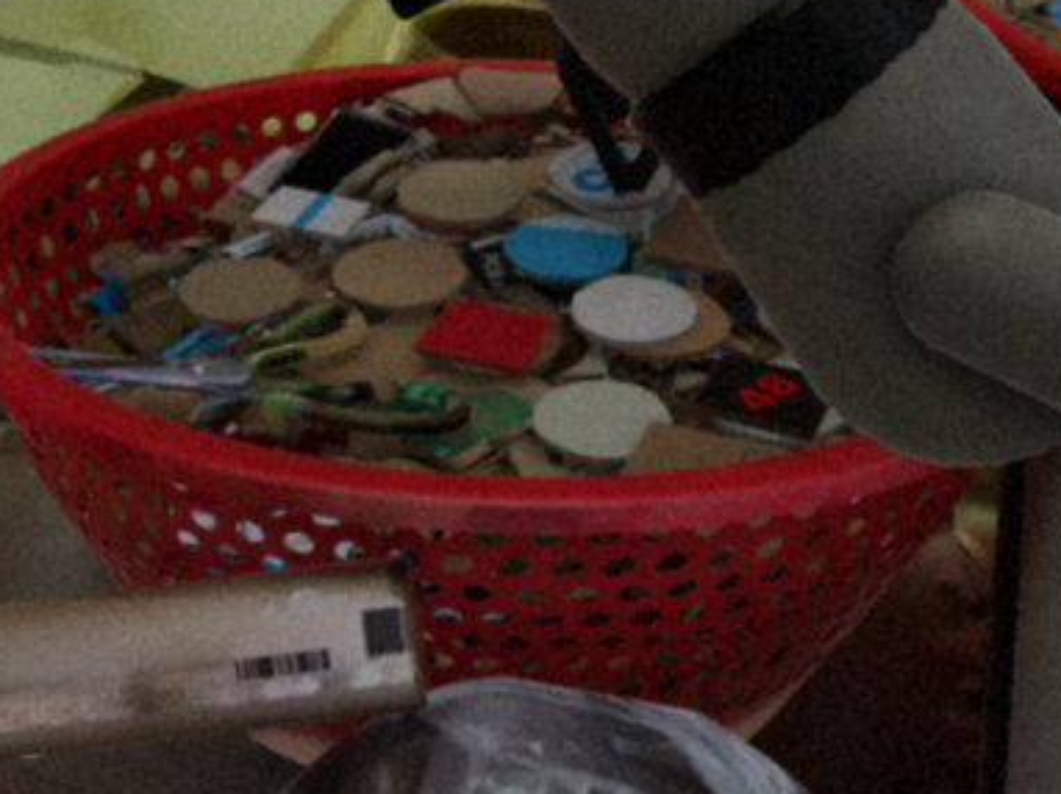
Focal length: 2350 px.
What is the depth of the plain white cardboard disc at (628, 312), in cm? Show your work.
True size ≈ 5.3 cm
Edge pixels: (572, 312), (697, 312)
Apparent size = 697 - 572 = 125 px
Distance = focal length * true size / apparent size = 2350 * 5.3 / 125 = 99.6 cm
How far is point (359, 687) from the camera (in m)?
0.772
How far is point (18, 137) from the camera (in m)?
1.322
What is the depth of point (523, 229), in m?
1.074
